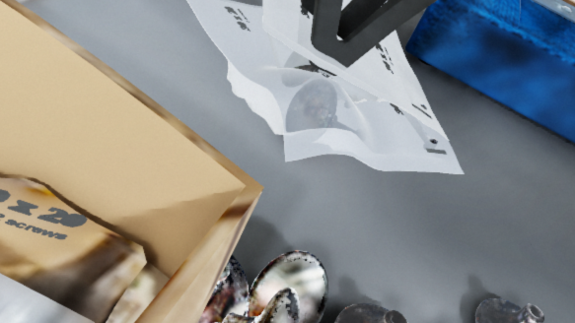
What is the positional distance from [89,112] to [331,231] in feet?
0.364

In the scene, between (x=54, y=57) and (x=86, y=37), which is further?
(x=86, y=37)

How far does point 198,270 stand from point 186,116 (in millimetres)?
147

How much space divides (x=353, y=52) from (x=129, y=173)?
0.134 metres

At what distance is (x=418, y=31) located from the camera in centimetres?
35.8

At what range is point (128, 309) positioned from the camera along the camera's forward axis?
132mm

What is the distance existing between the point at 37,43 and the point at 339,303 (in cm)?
12.2

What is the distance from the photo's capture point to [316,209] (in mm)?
229

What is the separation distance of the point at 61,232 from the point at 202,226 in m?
0.033

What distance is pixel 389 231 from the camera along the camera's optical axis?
23.4 cm

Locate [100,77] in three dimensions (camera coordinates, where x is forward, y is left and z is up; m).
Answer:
(0.137, 0.043, 0.020)

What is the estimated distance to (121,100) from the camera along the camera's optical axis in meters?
0.136

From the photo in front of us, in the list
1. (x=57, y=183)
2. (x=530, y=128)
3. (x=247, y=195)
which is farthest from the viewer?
(x=530, y=128)

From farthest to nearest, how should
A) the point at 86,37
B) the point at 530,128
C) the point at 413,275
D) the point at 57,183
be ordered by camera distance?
the point at 530,128 → the point at 86,37 → the point at 413,275 → the point at 57,183

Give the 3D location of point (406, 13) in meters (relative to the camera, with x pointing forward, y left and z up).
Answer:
(0.236, -0.049, 0.061)

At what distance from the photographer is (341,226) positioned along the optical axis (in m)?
0.226

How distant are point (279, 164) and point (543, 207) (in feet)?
0.478

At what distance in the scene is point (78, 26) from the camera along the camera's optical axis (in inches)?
10.44

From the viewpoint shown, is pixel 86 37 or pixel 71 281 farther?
pixel 86 37

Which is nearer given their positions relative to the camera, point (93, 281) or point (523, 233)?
point (93, 281)

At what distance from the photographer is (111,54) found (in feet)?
0.846

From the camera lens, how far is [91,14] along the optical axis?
0.276 metres

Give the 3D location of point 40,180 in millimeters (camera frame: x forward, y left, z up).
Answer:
(151, 62, -5)
